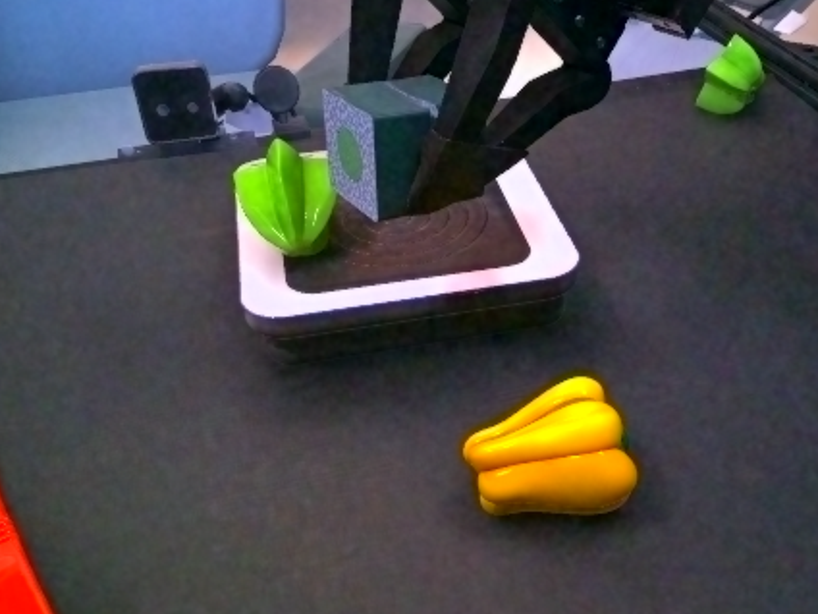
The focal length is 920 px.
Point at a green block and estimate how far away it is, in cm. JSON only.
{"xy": [388, 139], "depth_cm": 30.4}
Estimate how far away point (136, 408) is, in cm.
39.6
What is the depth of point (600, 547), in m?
0.34
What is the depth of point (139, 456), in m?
0.37
